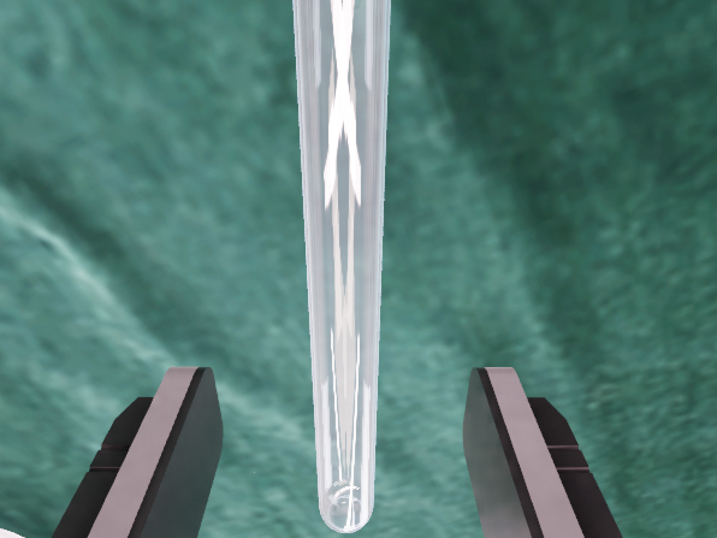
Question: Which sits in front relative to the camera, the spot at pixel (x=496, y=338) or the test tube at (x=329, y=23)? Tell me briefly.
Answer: The test tube at (x=329, y=23) is the nearer one.

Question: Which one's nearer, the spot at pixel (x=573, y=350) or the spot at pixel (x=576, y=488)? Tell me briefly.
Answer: That's the spot at pixel (x=576, y=488).

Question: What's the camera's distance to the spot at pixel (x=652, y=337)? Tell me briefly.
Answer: Maybe 15.6 centimetres.

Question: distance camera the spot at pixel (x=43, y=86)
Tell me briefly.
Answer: 11.6 centimetres, roughly.

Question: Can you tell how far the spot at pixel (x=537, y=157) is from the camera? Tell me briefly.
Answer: It's about 12.6 centimetres away.

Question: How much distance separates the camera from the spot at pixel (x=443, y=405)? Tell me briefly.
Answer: About 17.0 centimetres.

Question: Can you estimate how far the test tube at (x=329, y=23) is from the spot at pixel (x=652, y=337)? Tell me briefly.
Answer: Estimated: 13.1 centimetres.

